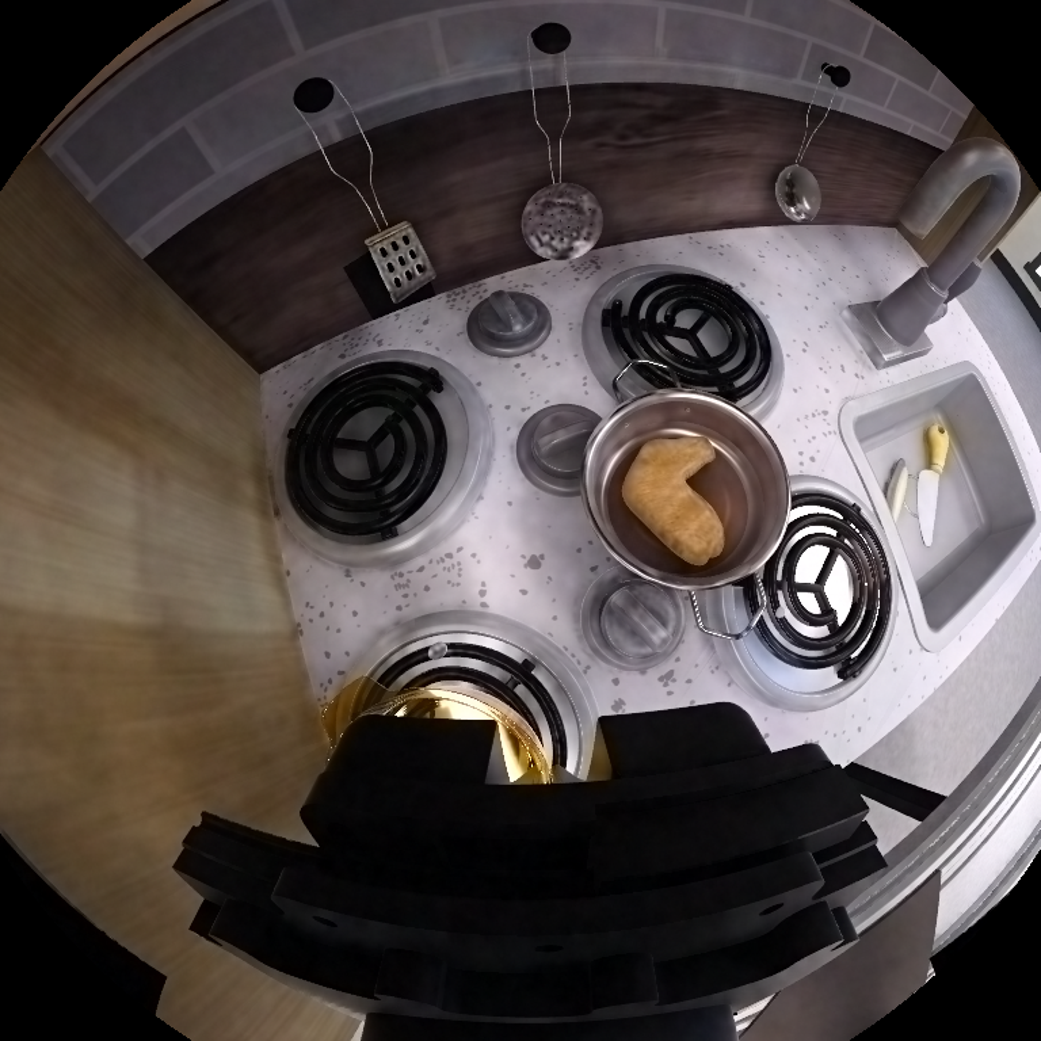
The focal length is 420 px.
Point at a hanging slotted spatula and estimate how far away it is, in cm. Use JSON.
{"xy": [415, 246], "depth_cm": 19.9}
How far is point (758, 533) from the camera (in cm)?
18.7
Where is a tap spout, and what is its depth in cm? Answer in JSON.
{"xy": [930, 271], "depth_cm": 15.8}
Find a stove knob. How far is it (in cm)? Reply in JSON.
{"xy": [644, 628], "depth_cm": 18.0}
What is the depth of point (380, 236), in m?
0.187
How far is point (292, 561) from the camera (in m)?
0.222
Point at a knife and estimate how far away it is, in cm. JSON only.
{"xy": [930, 487], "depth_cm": 26.1}
